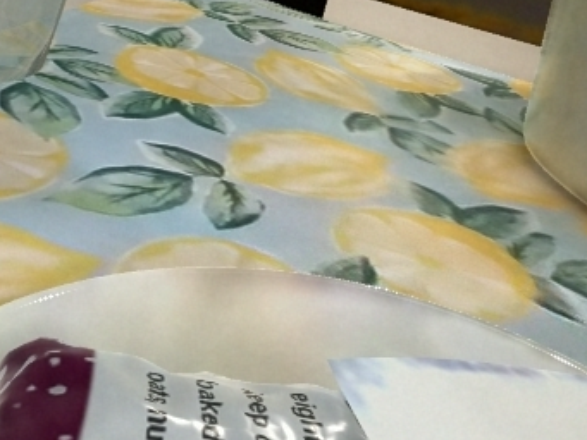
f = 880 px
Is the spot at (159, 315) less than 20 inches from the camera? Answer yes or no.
Yes.
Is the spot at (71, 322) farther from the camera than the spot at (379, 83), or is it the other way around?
spot at (379, 83)
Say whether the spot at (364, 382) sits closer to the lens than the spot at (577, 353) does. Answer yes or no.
Yes.
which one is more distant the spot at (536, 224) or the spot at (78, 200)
spot at (536, 224)
